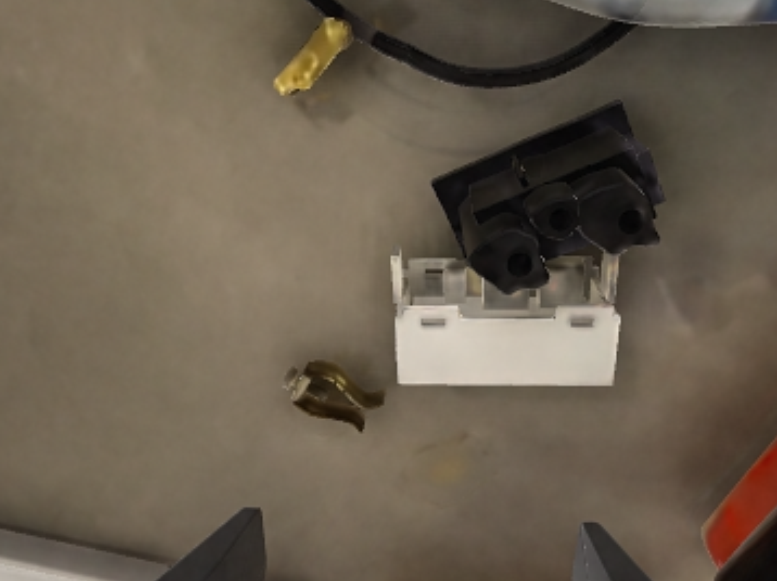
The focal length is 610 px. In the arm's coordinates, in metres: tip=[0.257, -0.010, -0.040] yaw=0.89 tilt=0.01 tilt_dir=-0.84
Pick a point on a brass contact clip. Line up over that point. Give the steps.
Brass contact clip: pixel (300, 393)
Where the gripper would land: (430, 391)
Offset right in the picture ≈ -0.029 m
Offset up in the picture ≈ 0.002 m
Picture right, in the arm's axes = (cos(yaw), sin(yaw)) = (cos(0.89), sin(0.89)) = (0.629, 0.777)
Picture up, in the arm's axes = (-sin(yaw), cos(yaw)) = (-0.777, 0.629)
Move = offset right · picture right + offset up · picture up = -0.029 · (0.629, 0.777) + 0.002 · (-0.777, 0.629) = (-0.020, -0.021) m
New position = tip + move = (0.257, -0.010) + (-0.020, -0.021) = (0.237, -0.031) m
Distance to move = √((-0.020)² + (-0.021)²) = 0.029 m
Lined up to begin with (within 0.02 m)? 0.029 ≥ 0.02, so no
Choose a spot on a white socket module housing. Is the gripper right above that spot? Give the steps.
White socket module housing: pixel (528, 343)
Where the gripper would land: (430, 391)
Offset right in the picture ≈ 0.019 m
Offset up in the picture ≈ 0.026 m
Picture right, in the arm's axes = (cos(yaw), sin(yaw)) = (cos(0.89), sin(0.89)) = (0.629, 0.777)
Picture up, in the arm's axes = (-sin(yaw), cos(yaw)) = (-0.777, 0.629)
Move = offset right · picture right + offset up · picture up = 0.019 · (0.629, 0.777) + 0.026 · (-0.777, 0.629) = (-0.008, 0.031) m
New position = tip + move = (0.257, -0.010) + (-0.008, 0.031) = (0.249, 0.021) m
Distance to move = √((-0.008)² + 0.031²) = 0.032 m
Lined up (within 0.02 m)? 0.032 ≥ 0.02, so no
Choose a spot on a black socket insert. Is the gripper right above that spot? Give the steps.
Black socket insert: pixel (606, 189)
Where the gripper would land: (430, 391)
Offset right in the picture ≈ 0.028 m
Offset up in the picture ≈ 0.057 m
Picture right, in the arm's axes = (cos(yaw), sin(yaw)) = (cos(0.89), sin(0.89)) = (0.629, 0.777)
Picture up, in the arm's axes = (-sin(yaw), cos(yaw)) = (-0.777, 0.629)
Move = offset right · picture right + offset up · picture up = 0.028 · (0.629, 0.777) + 0.057 · (-0.777, 0.629) = (-0.027, 0.058) m
New position = tip + move = (0.257, -0.010) + (-0.027, 0.058) = (0.230, 0.048) m
Distance to move = √((-0.027)² + 0.058²) = 0.064 m
Lined up (within 0.02 m)? 0.064 ≥ 0.02, so no
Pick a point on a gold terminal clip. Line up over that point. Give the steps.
Gold terminal clip: pixel (307, 59)
Where the gripper would land: (430, 391)
Offset right in the picture ≈ -0.023 m
Offset up in the picture ≈ 0.075 m
Picture right, in the arm's axes = (cos(yaw), sin(yaw)) = (cos(0.89), sin(0.89)) = (0.629, 0.777)
Picture up, in the arm's axes = (-sin(yaw), cos(yaw)) = (-0.777, 0.629)
Move = offset right · picture right + offset up · picture up = -0.023 · (0.629, 0.777) + 0.075 · (-0.777, 0.629) = (-0.073, 0.029) m
New position = tip + move = (0.257, -0.010) + (-0.073, 0.029) = (0.184, 0.019) m
Distance to move = √((-0.073)² + 0.029²) = 0.079 m
Lined up to begin with (within 0.02 m)? 0.079 ≥ 0.02, so no
